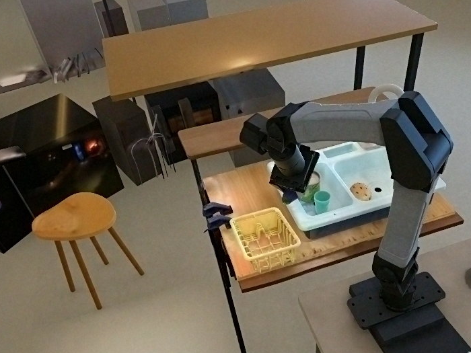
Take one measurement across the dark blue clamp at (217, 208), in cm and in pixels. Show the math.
Physical size ≈ 8.3 cm
Edges: (202, 211), (231, 206)
Size in the image = √((231 - 202)² + (211 - 206)²) = 29 px
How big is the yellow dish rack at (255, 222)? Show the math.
Physical size ≈ 13.2 cm
Edges: (240, 248), (293, 230)
Size in the image = √((293 - 240)² + (248 - 230)²) = 56 px
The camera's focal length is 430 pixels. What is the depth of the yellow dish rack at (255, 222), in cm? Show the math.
Depth = focal length · physical size / size in the image = 430 · 13.2 / 56 = 101.4 cm
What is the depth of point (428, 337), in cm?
86.2
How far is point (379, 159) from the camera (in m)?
1.198
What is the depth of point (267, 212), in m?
1.098
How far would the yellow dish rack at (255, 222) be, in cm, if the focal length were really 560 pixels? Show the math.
Depth = focal length · physical size / size in the image = 560 · 13.2 / 56 = 132.0 cm
